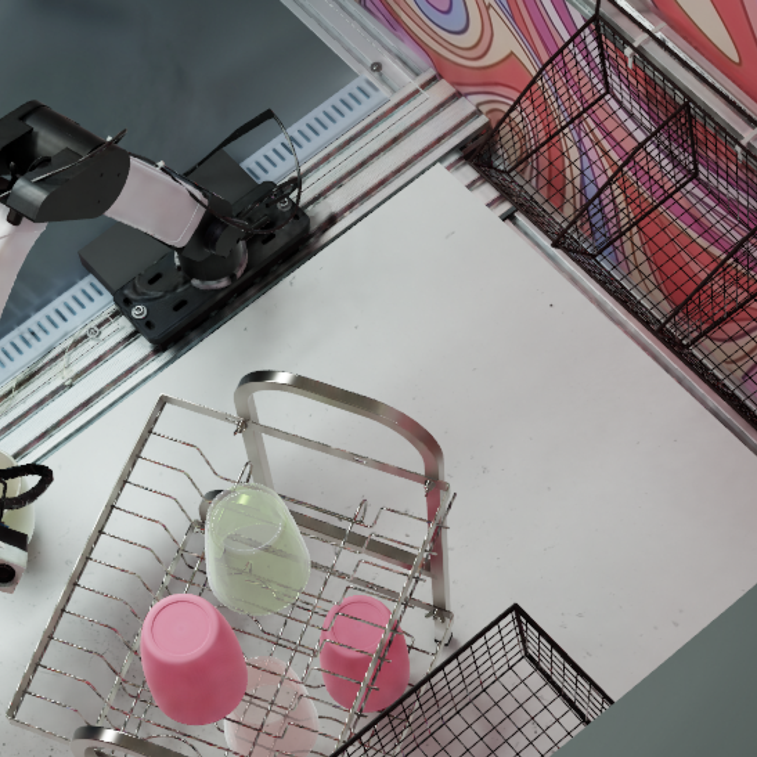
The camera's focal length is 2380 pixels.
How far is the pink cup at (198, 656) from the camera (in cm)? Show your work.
True size ≈ 7.5 cm
Edge pixels: (144, 675), (239, 643)
Apparent size = sqrt((239 - 144)^2 + (675 - 643)^2) = 100 px
Distance from the camera = focal length * true size / apparent size = 2380 * 7.5 / 100 = 178.5 cm
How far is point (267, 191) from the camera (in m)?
2.275
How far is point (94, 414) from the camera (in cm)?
227.8
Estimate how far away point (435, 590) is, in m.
2.032
